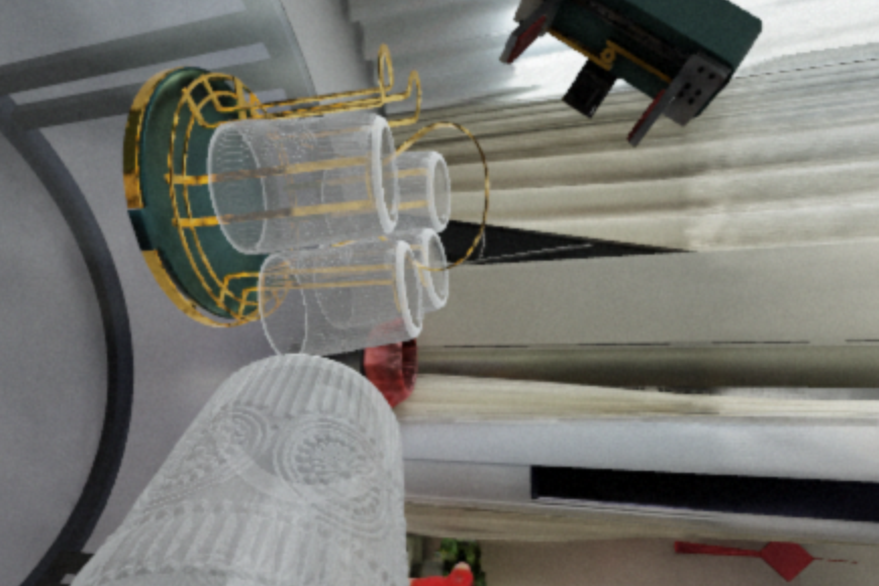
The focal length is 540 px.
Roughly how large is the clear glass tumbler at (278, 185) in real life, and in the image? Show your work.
Real size ≈ 11.4 cm
Edges: (210, 189), (398, 179)
Size in pixels = √((398 - 210)² + (189 - 179)²) = 188 px
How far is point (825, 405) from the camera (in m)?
1.304
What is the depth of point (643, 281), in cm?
149.8
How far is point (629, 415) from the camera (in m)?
1.407
